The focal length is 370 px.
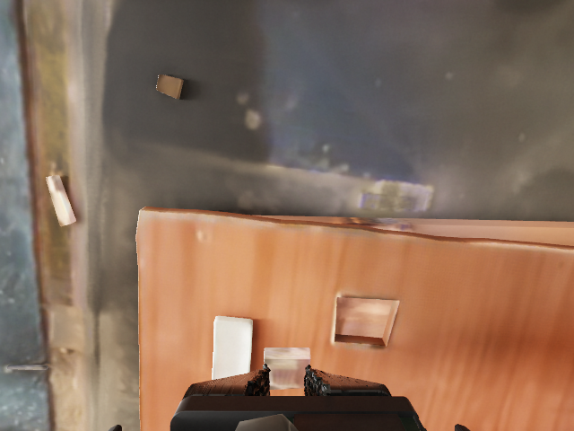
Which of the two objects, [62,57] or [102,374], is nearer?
[62,57]

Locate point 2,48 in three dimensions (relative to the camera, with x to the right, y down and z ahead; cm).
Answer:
(-15.6, -9.1, 20.3)

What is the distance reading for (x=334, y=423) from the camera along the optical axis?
100 mm

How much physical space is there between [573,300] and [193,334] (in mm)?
229

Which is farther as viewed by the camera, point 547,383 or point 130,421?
point 130,421

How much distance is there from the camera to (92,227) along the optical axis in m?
0.230

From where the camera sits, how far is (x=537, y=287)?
219 millimetres

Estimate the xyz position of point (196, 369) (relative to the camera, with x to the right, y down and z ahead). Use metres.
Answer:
(-0.056, 0.095, 0.228)

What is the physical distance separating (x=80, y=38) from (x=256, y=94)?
0.330 ft

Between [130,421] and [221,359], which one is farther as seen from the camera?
[130,421]

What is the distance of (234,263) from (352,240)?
0.068 m

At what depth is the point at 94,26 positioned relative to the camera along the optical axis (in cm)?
20.1

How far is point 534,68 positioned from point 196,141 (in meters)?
0.199

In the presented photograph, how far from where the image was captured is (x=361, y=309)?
23.1 centimetres

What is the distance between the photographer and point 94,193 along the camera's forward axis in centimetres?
22.4

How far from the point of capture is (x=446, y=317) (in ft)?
0.731

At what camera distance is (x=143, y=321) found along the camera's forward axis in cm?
21.9
